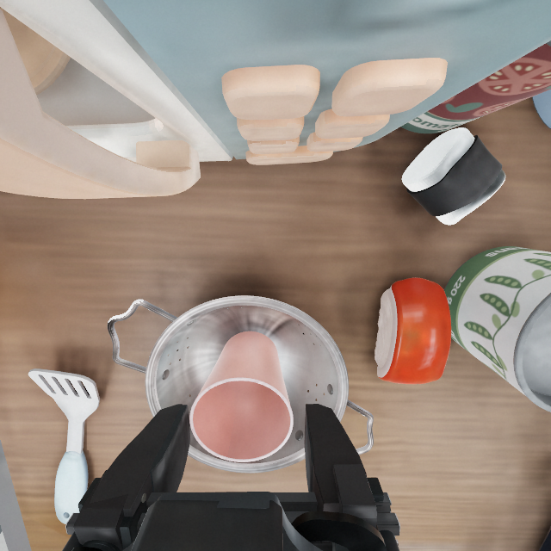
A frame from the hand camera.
1. what is distance of the pink tumbler @ (x=255, y=428) to the camera
I need it in millimetres. Answer in JSON.
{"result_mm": 137}
2. Say the depth of the white spatula @ (x=69, y=464). I need it in millimetres. Answer in JSON.
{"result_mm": 181}
3. I want to know how far the point at (x=96, y=194) is from the camera. I need it in millimetres. Answer in JSON.
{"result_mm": 57}
4. What distance separates the point at (x=492, y=182) from the camera (millimetres)? Answer in JSON.
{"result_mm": 116}
5. Estimate the distance between the camera and the point at (x=93, y=550). I need it in millimetres. Answer in JSON.
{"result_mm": 77}
